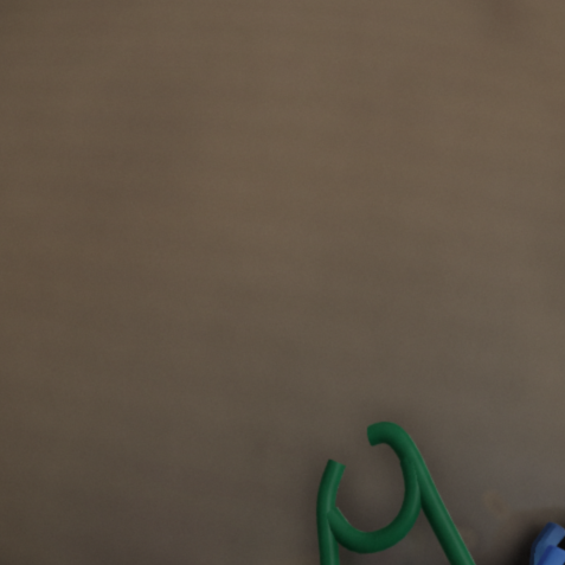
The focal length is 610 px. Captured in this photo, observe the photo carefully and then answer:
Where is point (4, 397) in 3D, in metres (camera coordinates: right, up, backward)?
(-0.134, -0.050, -0.266)

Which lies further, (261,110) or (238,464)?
(261,110)

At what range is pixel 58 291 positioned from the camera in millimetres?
277

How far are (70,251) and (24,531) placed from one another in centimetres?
13.2

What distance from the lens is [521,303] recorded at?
0.244 m

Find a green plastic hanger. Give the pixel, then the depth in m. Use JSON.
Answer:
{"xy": [415, 485], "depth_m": 0.189}

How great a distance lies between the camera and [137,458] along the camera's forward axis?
247 millimetres

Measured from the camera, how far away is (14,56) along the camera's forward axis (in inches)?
12.81

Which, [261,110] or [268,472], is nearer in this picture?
[268,472]

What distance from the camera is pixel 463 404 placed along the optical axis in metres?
0.234

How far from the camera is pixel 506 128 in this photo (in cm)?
26.9

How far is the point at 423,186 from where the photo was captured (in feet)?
0.869

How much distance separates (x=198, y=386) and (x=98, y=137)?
140 mm

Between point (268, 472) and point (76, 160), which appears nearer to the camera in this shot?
point (268, 472)

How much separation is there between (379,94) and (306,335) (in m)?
0.123

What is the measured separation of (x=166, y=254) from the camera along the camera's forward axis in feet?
0.896

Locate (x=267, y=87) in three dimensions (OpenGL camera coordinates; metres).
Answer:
(-0.009, 0.097, -0.292)

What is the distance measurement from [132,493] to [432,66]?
243mm
